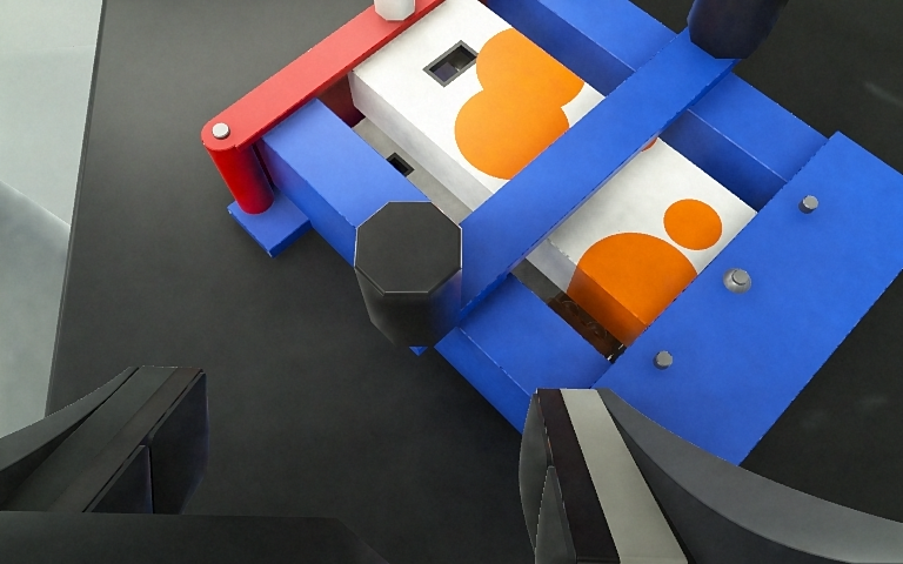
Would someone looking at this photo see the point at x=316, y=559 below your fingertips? yes
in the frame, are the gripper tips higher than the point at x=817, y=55 no
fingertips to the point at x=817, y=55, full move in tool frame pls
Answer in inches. right: 6.1 in, up: 2.8 in, forward: 6.8 in
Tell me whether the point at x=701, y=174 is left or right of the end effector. right
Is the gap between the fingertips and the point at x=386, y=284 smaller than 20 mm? no
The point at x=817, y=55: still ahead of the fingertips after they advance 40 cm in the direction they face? no
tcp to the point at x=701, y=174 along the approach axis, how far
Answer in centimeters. 9.1 cm
